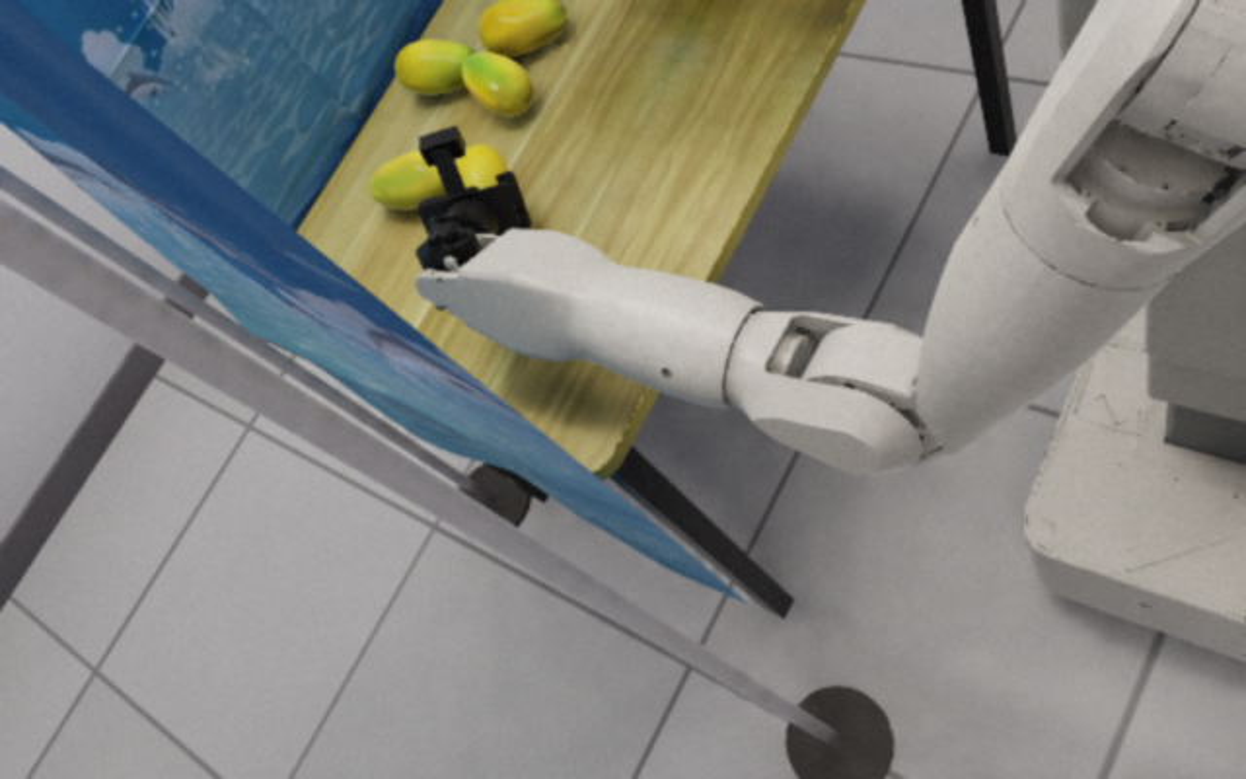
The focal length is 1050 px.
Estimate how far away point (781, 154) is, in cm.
113.8
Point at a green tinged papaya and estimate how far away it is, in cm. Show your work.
Position in the image: (503, 90)
Edges: (478, 101), (517, 62)
Size in pixels = √((517 - 478)² + (101 - 62)²) = 55 px
Physical size ≈ 6.6 cm
Depth = focal length × physical size / size in pixels = 1050 × 6.6 / 55 = 126.0 cm
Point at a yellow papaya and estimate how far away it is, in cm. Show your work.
Position in the image: (440, 67)
Edges: (431, 95), (437, 40)
Size in pixels = √((437 - 431)² + (95 - 40)²) = 55 px
Physical size ≈ 6.9 cm
Depth = focal length × physical size / size in pixels = 1050 × 6.9 / 55 = 131.7 cm
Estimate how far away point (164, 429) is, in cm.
245.2
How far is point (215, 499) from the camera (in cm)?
228.9
